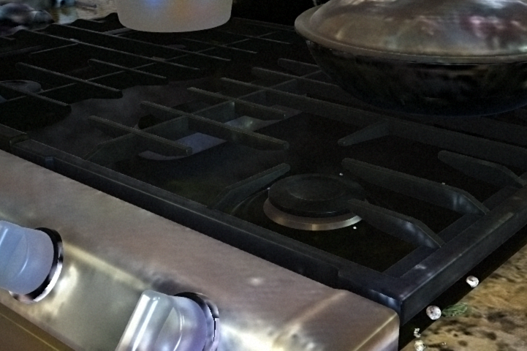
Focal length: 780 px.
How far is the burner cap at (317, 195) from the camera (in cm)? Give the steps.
Physical size ≈ 7.5 cm
Opposite edges: (268, 195), (365, 195)
Size in pixels = 365 − 268 = 97 px
Distance = focal length × physical size / size in pixels = 780 × 7.5 / 97 = 60.3 cm
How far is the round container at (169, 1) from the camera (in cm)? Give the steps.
Physical size ≈ 14.9 cm
Opposite edges: (114, 3), (232, 3)
Size in pixels = 232 − 114 = 118 px
Distance = focal length × physical size / size in pixels = 780 × 14.9 / 118 = 98.5 cm
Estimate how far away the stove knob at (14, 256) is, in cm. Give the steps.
Physical size ≈ 4.0 cm
Opposite edges: (5, 289), (24, 227)
Size in pixels = √((24 − 5)² + (289 − 227)²) = 65 px
Distance = focal length × physical size / size in pixels = 780 × 4.0 / 65 = 48.0 cm
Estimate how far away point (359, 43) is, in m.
0.630
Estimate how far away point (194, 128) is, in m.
0.674
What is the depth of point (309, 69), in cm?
82.6
